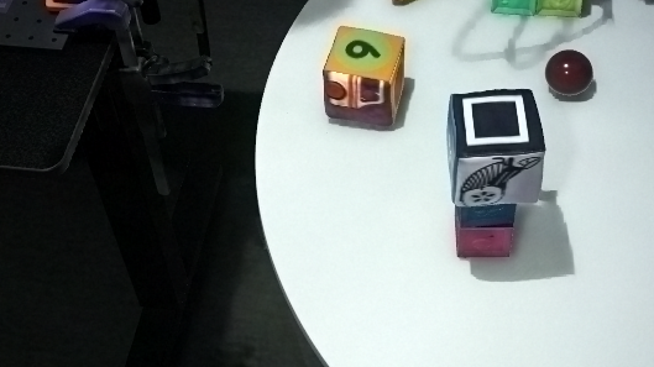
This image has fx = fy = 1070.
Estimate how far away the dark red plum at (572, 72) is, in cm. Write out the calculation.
Real span: about 5.3 cm
Opposite edges: (545, 72), (593, 72)
Apparent span = 593 - 545 = 48 px
Distance = focal length * real span / apparent span = 1070 * 5.3 / 48 = 118.1 cm
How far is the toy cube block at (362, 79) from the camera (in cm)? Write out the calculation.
Real span: about 10.6 cm
Opposite edges: (356, 122), (371, 29)
Apparent span = sqrt((371 - 356)^2 + (122 - 29)^2) = 94 px
Distance = focal length * real span / apparent span = 1070 * 10.6 / 94 = 120.7 cm
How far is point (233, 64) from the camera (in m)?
2.30
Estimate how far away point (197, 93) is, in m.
1.20
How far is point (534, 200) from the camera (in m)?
1.01
